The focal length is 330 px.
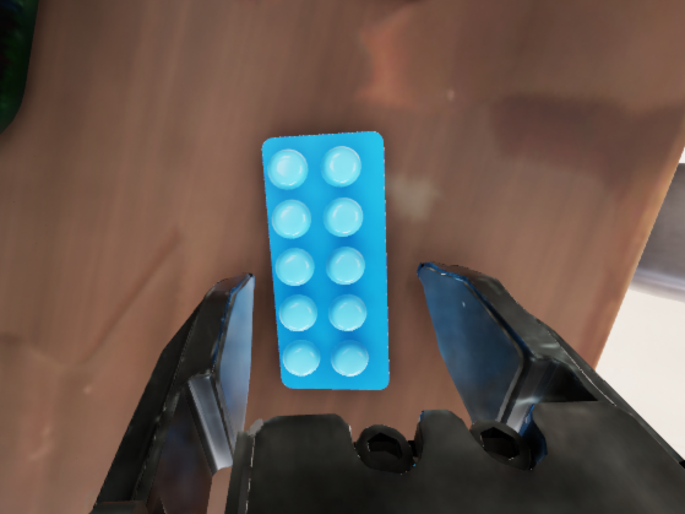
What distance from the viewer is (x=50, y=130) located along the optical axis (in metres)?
0.101

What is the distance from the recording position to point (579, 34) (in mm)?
124

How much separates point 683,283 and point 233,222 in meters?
0.298

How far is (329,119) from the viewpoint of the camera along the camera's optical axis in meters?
0.115

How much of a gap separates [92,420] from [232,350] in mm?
96

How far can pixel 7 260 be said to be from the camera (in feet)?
0.339

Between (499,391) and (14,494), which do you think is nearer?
(499,391)

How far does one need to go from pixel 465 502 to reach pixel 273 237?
0.319 feet

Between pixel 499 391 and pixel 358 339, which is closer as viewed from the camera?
pixel 499 391

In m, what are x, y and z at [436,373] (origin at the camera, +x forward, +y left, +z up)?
(0.131, -0.034, -0.044)

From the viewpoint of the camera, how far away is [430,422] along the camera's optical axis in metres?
0.032

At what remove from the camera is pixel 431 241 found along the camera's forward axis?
4.92 inches

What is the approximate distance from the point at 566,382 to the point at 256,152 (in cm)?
10.2

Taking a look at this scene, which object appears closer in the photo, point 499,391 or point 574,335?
point 499,391

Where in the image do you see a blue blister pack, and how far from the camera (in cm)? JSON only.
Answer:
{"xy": [338, 286], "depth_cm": 11.9}

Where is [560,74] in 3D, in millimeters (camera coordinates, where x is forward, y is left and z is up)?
(124, -72, 62)

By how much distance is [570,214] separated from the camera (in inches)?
5.15

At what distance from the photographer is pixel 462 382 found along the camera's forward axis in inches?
3.37
